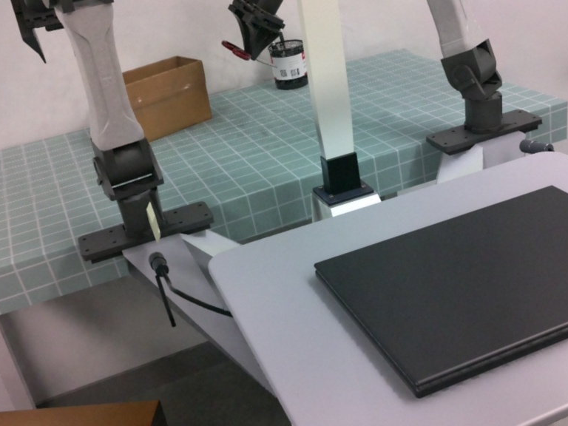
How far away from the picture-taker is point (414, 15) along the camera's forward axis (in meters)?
1.814

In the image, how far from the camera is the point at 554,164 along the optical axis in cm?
93.4

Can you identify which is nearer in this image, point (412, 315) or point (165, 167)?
point (412, 315)

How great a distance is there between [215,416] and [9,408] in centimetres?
53.0

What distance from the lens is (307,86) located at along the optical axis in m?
1.657

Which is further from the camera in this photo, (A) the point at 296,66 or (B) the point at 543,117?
(A) the point at 296,66

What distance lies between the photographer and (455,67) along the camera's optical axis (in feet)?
3.761

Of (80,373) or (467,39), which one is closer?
(467,39)

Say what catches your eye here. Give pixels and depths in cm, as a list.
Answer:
- laptop computer (422, 302): 67.0 cm
- black mesh pen holder (291, 66): 162.5 cm

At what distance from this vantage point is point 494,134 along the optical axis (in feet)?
3.866

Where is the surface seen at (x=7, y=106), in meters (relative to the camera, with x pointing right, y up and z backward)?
(-0.603, 0.233, -1.550)

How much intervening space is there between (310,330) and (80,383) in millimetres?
1348

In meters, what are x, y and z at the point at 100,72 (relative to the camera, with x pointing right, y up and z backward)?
(-0.243, 0.186, -0.939)

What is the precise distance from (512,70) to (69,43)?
1.214 meters

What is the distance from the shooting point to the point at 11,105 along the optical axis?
61.11 inches

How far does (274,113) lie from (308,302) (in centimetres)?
83.9

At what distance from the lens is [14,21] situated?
149.3 cm

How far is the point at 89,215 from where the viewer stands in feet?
3.875
